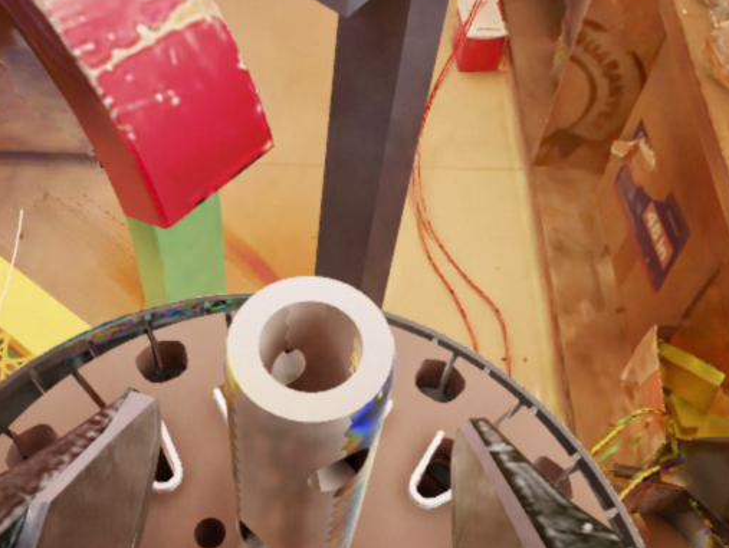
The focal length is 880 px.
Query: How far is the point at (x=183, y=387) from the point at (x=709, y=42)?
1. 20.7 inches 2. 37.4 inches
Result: 1.
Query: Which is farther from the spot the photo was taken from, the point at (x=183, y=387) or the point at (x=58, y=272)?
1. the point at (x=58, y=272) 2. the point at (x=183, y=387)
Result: 1.
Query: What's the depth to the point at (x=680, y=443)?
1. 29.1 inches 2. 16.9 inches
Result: 1.
